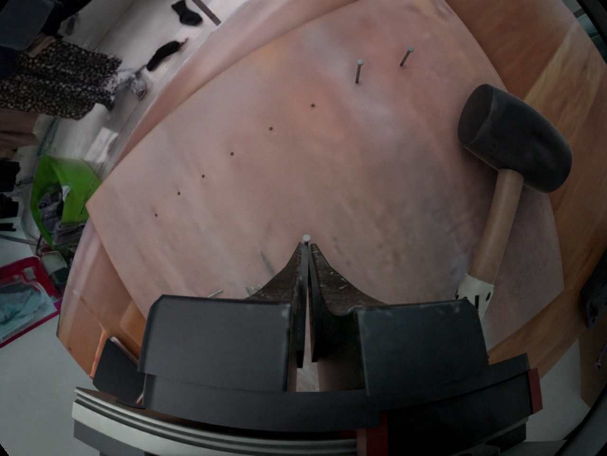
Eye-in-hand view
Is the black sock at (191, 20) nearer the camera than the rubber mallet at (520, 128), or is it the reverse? rubber mallet
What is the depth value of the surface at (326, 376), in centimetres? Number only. 7.1
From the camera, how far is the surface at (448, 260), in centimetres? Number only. 17.2
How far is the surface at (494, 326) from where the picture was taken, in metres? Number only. 0.178
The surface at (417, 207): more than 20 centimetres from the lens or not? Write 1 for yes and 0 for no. 0
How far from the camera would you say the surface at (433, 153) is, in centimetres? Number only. 16.0
